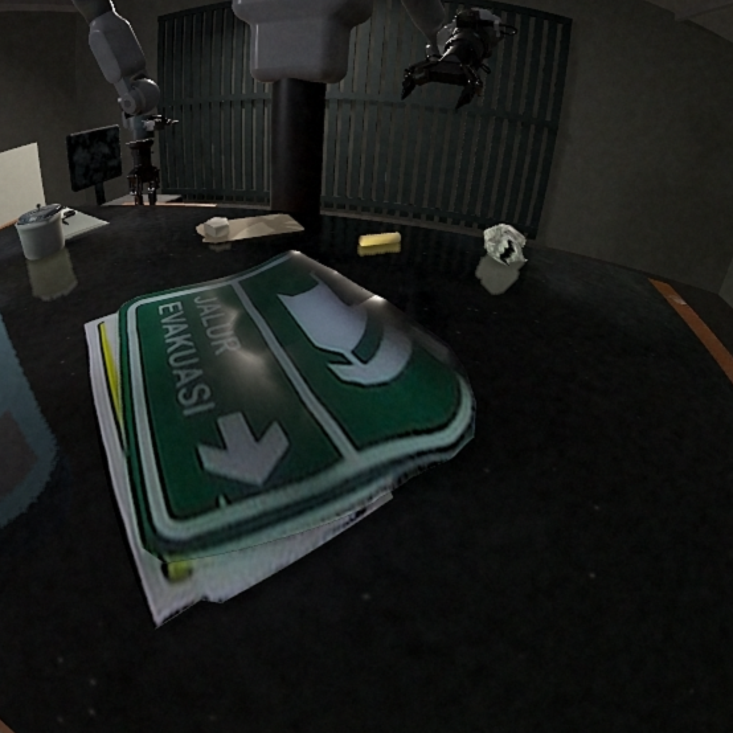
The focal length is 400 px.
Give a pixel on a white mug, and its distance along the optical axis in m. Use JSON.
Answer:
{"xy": [37, 232], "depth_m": 0.424}

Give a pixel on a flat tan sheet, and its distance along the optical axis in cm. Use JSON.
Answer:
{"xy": [283, 221], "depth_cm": 58.1}

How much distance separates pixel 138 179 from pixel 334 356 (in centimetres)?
85.5

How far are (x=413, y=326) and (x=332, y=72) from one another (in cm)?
73.3

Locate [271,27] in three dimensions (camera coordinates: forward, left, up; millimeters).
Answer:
(627, 206, 728)

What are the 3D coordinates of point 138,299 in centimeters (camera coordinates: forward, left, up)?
(35.6, 23.1, 6.5)

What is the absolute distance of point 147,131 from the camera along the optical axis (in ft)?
2.45

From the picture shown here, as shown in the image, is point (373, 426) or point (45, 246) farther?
point (45, 246)

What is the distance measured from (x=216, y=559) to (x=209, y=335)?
198 mm

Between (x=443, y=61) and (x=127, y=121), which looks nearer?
(x=443, y=61)

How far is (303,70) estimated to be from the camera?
0.69 meters

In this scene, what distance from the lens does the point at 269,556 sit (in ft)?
0.57

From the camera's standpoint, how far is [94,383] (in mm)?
255

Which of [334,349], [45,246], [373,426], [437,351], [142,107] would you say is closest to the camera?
[373,426]

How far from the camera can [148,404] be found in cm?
24.4

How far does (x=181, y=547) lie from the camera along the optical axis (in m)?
0.17

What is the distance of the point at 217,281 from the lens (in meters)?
0.40

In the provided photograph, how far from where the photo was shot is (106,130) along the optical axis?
59.80 inches

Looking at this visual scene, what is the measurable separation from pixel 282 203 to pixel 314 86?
29.1cm
